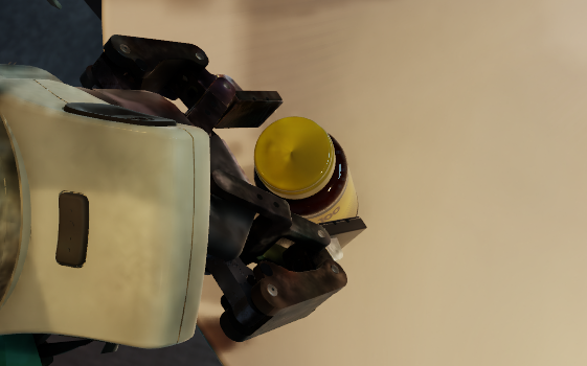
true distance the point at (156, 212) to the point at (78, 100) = 5 cm
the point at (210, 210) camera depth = 35 cm
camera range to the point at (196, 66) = 41 cm
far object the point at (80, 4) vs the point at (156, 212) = The point at (80, 4)
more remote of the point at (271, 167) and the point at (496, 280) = The point at (496, 280)
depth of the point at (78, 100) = 27 cm
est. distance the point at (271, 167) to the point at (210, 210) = 9 cm
